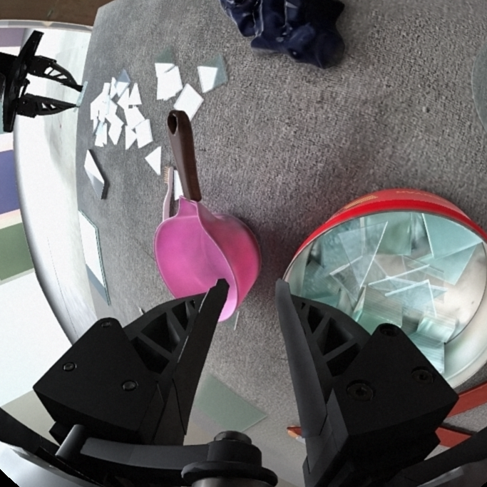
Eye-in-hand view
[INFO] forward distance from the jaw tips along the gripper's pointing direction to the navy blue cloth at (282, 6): 17 cm
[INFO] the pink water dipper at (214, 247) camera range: 42 cm
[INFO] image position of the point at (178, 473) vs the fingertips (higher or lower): lower
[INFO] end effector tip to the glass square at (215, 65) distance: 34 cm
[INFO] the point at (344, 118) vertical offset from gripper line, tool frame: 12 cm up
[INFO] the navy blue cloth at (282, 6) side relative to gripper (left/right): right
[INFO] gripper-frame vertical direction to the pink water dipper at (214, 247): down
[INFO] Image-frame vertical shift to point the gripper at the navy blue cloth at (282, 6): up
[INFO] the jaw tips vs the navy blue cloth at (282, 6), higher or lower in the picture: lower
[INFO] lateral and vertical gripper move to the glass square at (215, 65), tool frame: 5 cm left / 23 cm up
